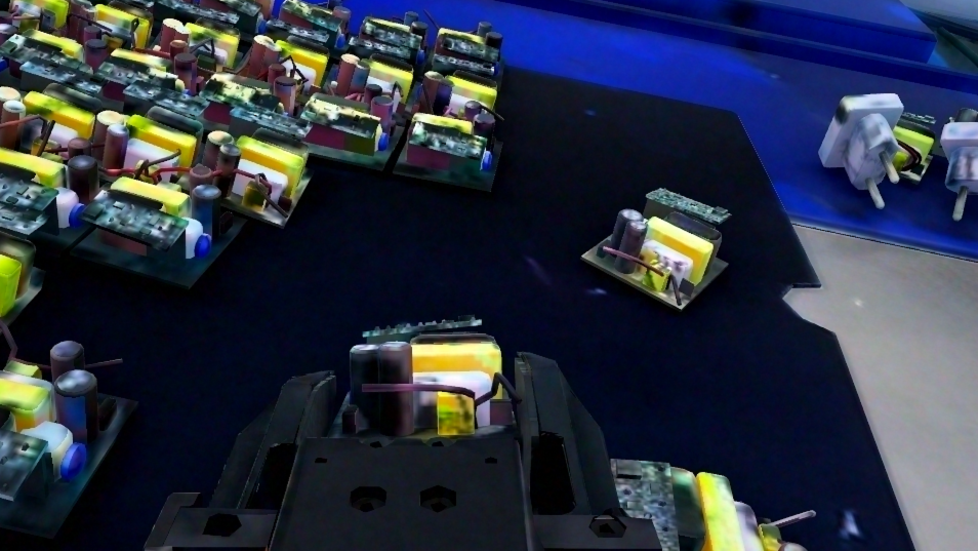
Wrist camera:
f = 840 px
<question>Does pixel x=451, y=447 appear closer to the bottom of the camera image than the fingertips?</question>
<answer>yes</answer>
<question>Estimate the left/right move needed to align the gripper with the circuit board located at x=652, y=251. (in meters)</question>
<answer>0.083 metres to the right</answer>
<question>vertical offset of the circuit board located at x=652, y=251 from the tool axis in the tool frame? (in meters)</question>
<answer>0.012 metres down</answer>
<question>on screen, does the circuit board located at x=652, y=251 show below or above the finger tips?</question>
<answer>above</answer>
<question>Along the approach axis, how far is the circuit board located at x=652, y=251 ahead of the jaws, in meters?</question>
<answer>0.105 metres</answer>
